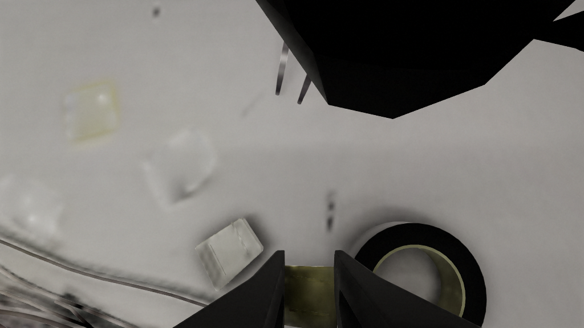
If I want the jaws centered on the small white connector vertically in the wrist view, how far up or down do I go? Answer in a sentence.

In the gripper's frame, the small white connector's up/down displacement from the approach line is 1.8 cm down.

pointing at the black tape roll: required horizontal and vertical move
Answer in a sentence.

To line the gripper up with the black tape roll, it should move 6.3 cm right and 2.3 cm down.

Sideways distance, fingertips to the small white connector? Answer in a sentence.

To be in line with the small white connector, the fingertips should slide 3.8 cm left.

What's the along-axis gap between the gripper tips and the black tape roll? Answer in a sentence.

Counting only the direction the gripper points, the black tape roll is ahead of the jaw tips by 1.2 cm.

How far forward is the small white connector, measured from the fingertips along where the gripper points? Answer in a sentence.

Along the tool axis, the small white connector sits beyond the tool tip by 2.3 cm.

